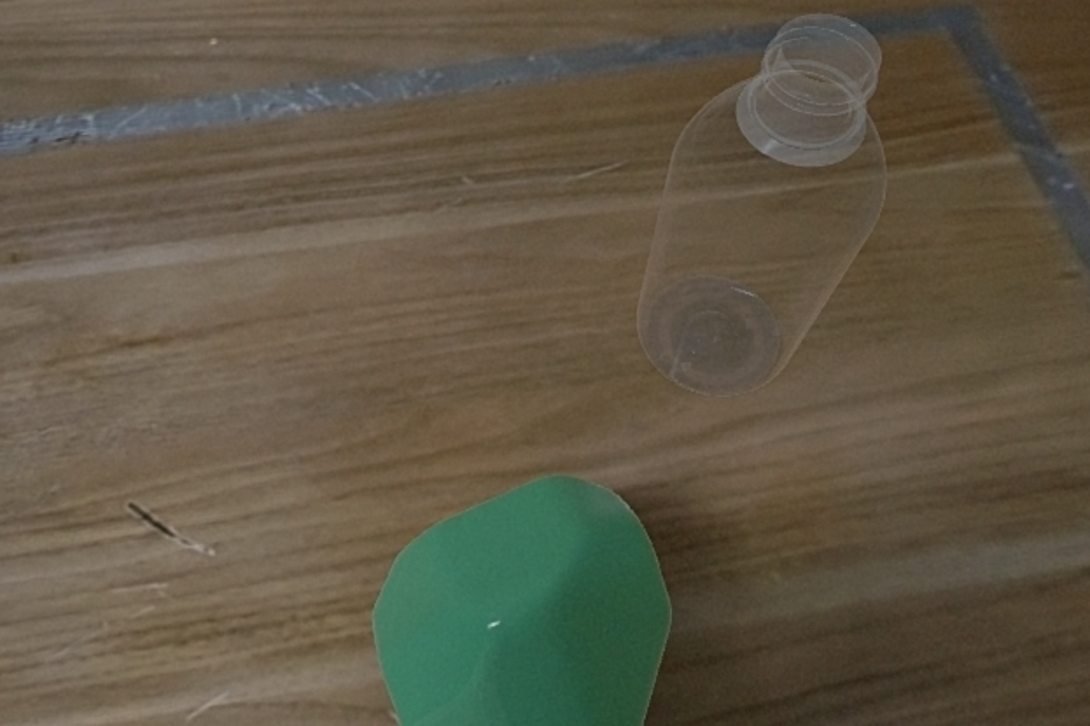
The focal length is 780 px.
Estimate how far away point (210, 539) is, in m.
0.27
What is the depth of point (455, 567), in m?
0.19
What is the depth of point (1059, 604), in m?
0.26
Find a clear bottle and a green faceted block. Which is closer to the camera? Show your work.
Clear bottle: pixel (768, 242), depth ≈ 20.2 cm
Green faceted block: pixel (527, 578), depth ≈ 17.4 cm
Comparison: 17.4 < 20.2
Answer: green faceted block
